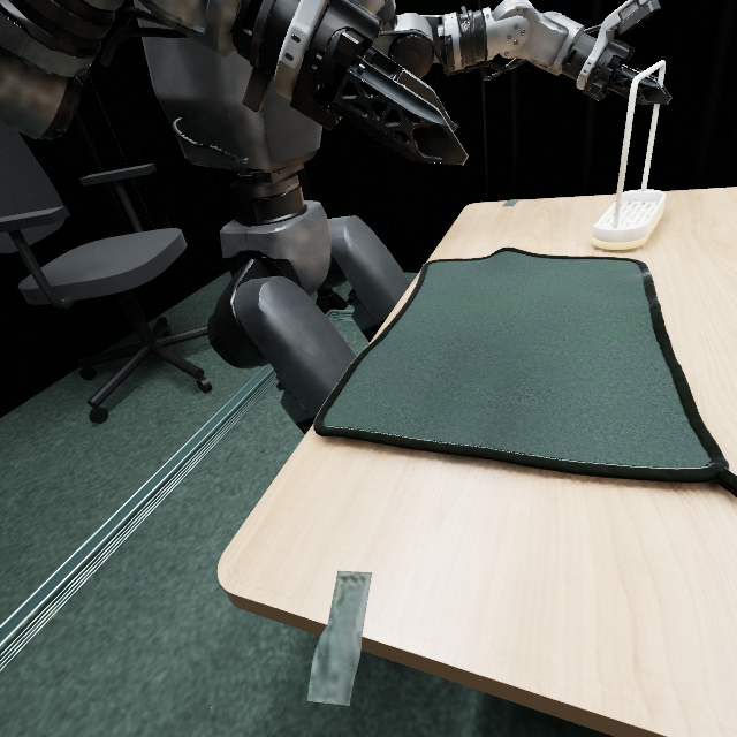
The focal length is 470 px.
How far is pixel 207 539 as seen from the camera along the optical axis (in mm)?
1132

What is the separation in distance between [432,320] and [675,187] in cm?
148.3

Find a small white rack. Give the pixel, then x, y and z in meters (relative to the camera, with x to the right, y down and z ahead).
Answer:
(635, 211), at (0.370, -0.218, 0.652)

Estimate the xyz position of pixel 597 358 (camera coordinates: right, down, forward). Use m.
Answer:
(0.198, -0.008, 0.406)

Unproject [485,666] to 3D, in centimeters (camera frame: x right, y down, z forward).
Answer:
(5.6, 14.3, 22.6)

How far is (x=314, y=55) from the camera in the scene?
25.4cm

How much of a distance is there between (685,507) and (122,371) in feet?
5.786

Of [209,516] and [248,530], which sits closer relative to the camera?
[248,530]

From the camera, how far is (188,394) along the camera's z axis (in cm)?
168.7

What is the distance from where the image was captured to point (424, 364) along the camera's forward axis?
442 mm

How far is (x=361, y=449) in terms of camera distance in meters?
0.367

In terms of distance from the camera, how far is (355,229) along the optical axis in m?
0.701

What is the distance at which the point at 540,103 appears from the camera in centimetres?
164.3

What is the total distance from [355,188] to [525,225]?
157.3 cm

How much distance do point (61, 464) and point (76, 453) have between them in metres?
0.053

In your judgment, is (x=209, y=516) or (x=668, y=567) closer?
(x=668, y=567)

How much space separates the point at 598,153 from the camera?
1589 millimetres
